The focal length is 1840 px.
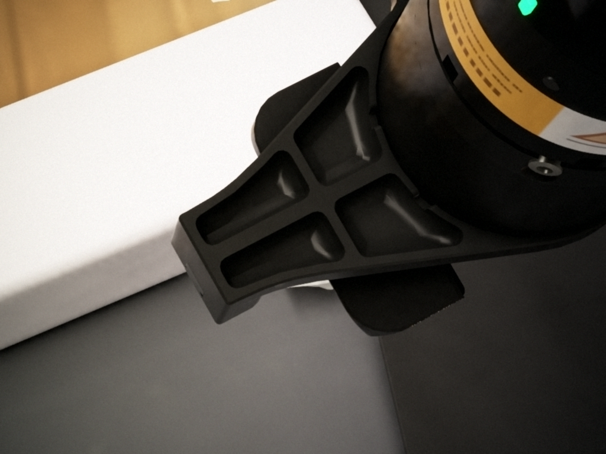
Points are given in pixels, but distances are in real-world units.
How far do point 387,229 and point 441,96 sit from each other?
44 mm

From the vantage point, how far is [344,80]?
1.193 feet

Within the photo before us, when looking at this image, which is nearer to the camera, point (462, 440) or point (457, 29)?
point (457, 29)

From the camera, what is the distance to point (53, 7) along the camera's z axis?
547mm

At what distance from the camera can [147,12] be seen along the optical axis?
54.6cm

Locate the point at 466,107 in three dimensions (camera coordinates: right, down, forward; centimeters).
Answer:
(2.8, -2.1, 31.6)

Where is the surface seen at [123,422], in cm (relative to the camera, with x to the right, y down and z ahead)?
(-4.7, 5.1, 47.7)

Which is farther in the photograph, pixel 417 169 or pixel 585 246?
pixel 585 246

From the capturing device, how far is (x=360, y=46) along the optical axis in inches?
14.31

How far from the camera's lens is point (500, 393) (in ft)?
1.553

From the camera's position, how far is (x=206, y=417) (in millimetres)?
478

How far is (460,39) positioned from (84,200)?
195mm

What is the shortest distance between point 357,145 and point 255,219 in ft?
0.085

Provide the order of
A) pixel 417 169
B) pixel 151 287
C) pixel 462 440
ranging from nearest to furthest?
pixel 417 169
pixel 462 440
pixel 151 287

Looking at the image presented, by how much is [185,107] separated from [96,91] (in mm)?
25

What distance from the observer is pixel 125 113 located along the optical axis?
1.607 feet

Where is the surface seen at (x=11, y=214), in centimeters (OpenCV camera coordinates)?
(-7.5, -0.3, 47.4)

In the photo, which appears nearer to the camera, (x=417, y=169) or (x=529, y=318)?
(x=417, y=169)

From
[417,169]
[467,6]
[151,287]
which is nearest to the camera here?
[467,6]

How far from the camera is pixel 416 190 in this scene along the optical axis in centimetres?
35.7

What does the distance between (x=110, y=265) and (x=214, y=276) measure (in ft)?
0.434

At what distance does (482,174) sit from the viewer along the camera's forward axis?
1.092ft

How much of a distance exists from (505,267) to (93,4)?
15.0 centimetres
